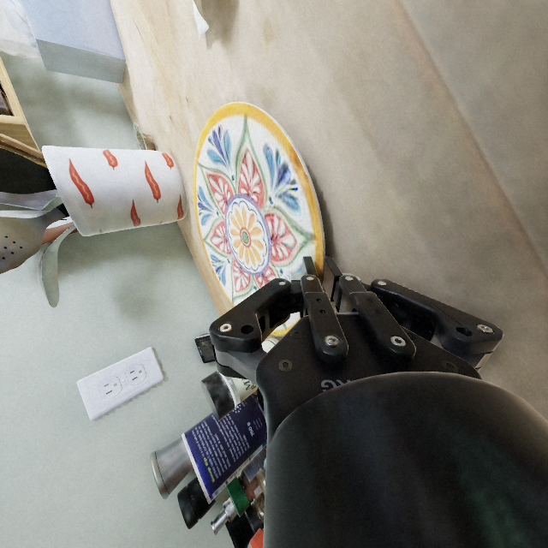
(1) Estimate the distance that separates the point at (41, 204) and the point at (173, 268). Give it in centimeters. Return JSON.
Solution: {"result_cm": 23.6}
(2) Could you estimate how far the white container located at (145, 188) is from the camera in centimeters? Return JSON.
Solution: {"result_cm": 34.3}
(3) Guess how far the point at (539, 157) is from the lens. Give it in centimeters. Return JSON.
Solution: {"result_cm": 8.0}
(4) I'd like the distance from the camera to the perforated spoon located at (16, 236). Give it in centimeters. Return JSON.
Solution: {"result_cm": 26.1}
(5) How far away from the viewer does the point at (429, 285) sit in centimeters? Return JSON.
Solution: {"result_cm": 12.4}
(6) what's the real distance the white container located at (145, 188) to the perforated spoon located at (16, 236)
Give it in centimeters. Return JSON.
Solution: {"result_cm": 17.1}
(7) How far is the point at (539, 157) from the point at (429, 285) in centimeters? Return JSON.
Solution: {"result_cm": 7.0}
